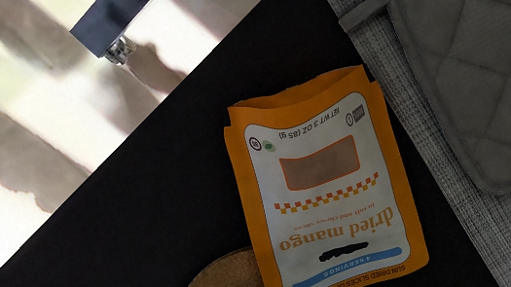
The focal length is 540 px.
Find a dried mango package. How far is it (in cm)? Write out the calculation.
Location: (349, 161)
Opposite edges: (244, 211), (403, 165)
Size in pixels = sqrt((403 - 244)^2 + (211 - 165)^2) = 166 px
Actual size: about 13.7 cm
Depth = focal length * actual size / size in pixels = 540 * 13.7 / 166 = 44.6 cm
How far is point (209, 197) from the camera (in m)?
0.460
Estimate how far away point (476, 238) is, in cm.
48.2
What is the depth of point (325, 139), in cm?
40.1
